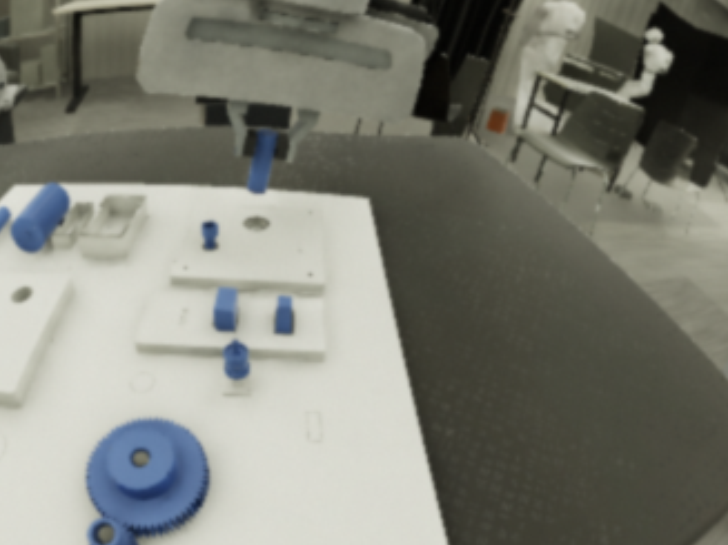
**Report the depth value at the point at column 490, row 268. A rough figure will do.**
41cm

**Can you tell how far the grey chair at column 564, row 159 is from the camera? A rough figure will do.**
198cm

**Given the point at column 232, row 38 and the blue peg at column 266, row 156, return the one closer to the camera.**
the point at column 232, row 38

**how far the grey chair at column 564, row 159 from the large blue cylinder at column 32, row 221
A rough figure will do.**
209cm

